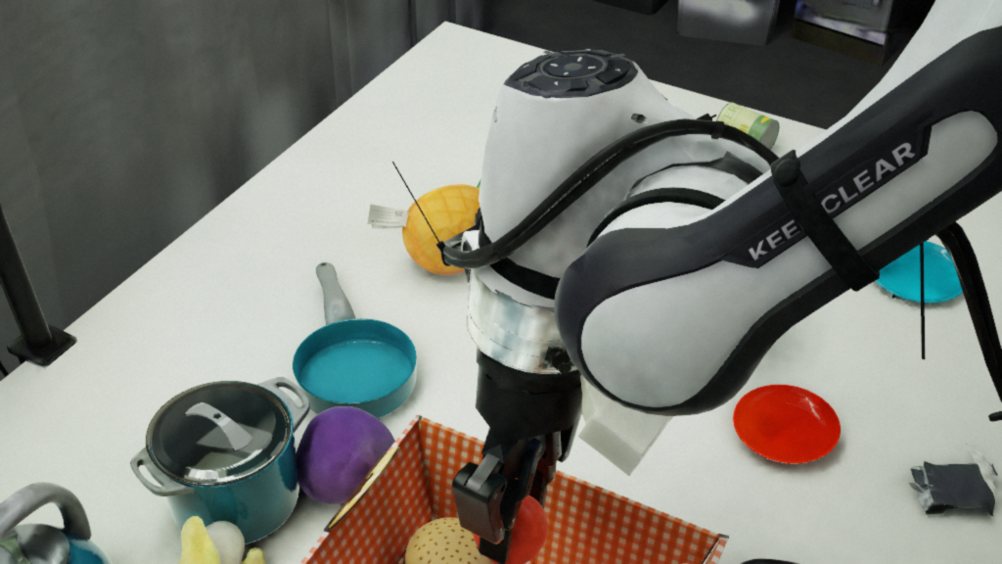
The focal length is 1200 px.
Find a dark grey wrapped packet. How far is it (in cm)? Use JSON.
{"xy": [968, 483], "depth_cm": 101.2}
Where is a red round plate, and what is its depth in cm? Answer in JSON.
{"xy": [774, 428], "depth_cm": 107.1}
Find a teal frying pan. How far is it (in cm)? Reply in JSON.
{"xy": [348, 365], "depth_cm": 113.0}
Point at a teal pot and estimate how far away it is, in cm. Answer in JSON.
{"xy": [273, 493], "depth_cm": 95.4}
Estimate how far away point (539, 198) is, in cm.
63.7
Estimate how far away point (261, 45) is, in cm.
224.2
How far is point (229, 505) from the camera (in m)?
0.934
